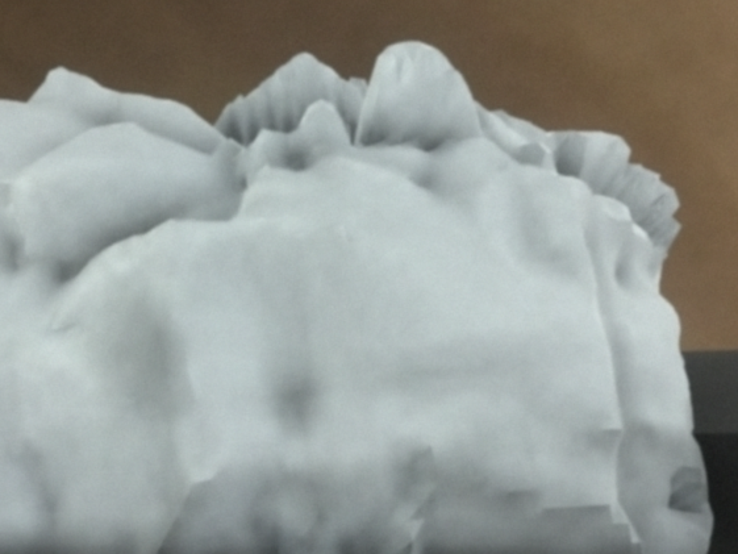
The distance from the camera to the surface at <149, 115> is 15 centimeters.
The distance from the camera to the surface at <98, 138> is 14 centimeters.
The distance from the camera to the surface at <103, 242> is 13 centimeters.
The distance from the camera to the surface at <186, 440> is 12 centimeters.
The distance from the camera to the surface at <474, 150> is 14 centimeters.
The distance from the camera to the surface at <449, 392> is 12 centimeters.
